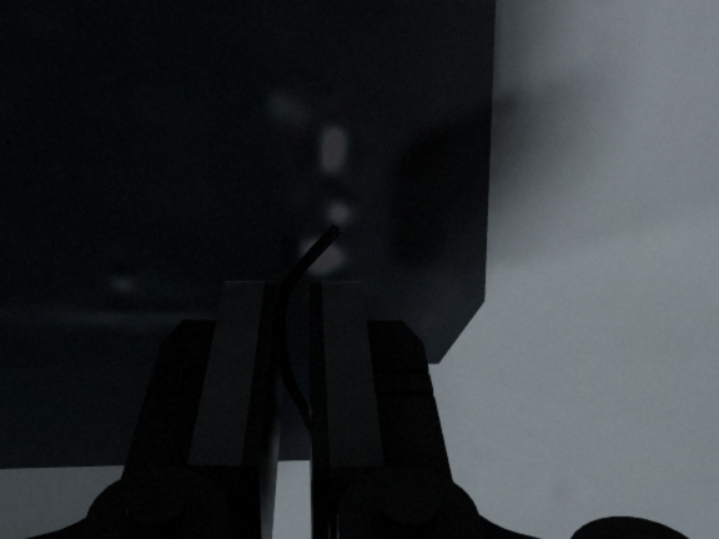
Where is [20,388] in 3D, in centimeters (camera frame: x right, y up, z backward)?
(-5.8, -2.0, -15.2)

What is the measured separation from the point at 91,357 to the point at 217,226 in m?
0.03

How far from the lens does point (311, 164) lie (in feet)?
0.43

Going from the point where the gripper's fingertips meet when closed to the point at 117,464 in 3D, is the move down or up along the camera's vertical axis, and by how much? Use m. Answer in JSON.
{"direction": "down", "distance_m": 0.022}

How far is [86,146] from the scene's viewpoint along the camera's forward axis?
0.13 meters

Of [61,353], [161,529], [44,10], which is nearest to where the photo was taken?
[161,529]

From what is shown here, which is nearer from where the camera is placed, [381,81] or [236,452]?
[236,452]

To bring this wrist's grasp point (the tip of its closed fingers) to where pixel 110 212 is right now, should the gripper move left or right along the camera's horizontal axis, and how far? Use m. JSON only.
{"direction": "left", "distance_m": 0.029}

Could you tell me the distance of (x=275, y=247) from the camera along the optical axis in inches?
5.45

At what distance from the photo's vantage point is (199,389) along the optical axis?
10.0 cm

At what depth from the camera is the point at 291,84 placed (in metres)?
0.13

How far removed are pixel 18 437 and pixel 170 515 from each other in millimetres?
95

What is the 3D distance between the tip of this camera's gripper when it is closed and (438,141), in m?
0.04

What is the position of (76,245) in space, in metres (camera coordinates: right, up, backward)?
(-0.043, 0.004, -0.138)

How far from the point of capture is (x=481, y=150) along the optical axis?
13.1 cm

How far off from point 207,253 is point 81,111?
0.03m

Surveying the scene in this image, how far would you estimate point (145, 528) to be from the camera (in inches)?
2.89

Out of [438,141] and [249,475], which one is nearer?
[249,475]

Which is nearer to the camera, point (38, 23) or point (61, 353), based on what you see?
point (38, 23)

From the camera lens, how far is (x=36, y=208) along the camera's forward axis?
0.14 meters

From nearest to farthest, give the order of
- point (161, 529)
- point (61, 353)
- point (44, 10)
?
point (161, 529), point (44, 10), point (61, 353)

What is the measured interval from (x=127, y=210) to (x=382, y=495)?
0.244 feet

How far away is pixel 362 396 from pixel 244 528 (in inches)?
0.69

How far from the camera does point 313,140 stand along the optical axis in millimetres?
130

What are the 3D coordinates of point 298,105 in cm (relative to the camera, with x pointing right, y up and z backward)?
(-0.8, 2.3, -12.7)

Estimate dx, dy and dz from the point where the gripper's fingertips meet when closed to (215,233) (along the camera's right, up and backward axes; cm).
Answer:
(-1.4, 1.8, -2.3)

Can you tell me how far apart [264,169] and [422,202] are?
24 mm
